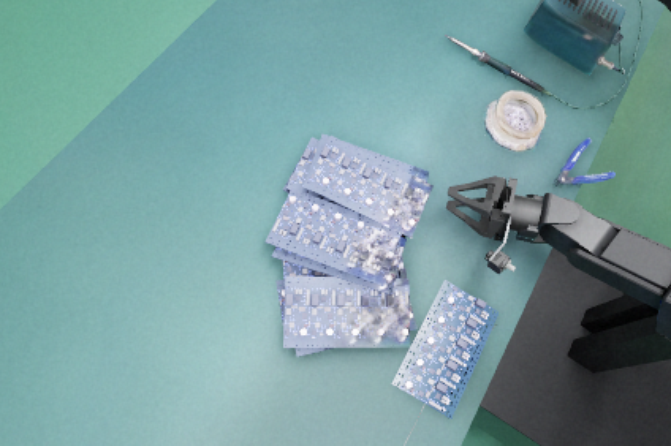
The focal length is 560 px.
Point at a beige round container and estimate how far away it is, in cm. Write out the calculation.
Pixel: (505, 130)
Opposite edges: (506, 140), (530, 93)
Span in pixels = √((530 − 506)² + (140 − 93)²) = 53 px
Real span ≈ 10.2 cm
Depth = focal length × real span ÷ span in pixels = 560 × 10.2 ÷ 53 = 107.8 cm
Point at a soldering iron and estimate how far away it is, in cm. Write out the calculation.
Pixel: (496, 65)
Opposite edges: (447, 34), (549, 96)
Span in pixels = √((549 − 447)² + (96 − 34)²) = 119 px
Real span ≈ 23.4 cm
Depth = focal length × real span ÷ span in pixels = 560 × 23.4 ÷ 119 = 110.1 cm
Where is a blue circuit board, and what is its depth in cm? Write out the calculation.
Pixel: (453, 348)
Opposite edges: (421, 401), (474, 297)
Span in pixels = √((474 − 421)² + (401 − 297)²) = 117 px
Real span ≈ 18.6 cm
Depth = focal length × real span ÷ span in pixels = 560 × 18.6 ÷ 117 = 89.0 cm
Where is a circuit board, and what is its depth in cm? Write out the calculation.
Pixel: (372, 187)
Opposite edges: (316, 160), (422, 212)
Span in pixels = √((422 − 316)² + (212 − 160)²) = 118 px
Real span ≈ 18.8 cm
Depth = focal length × real span ÷ span in pixels = 560 × 18.8 ÷ 118 = 89.2 cm
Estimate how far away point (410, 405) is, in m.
0.830
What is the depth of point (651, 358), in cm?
120.7
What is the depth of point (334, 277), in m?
0.838
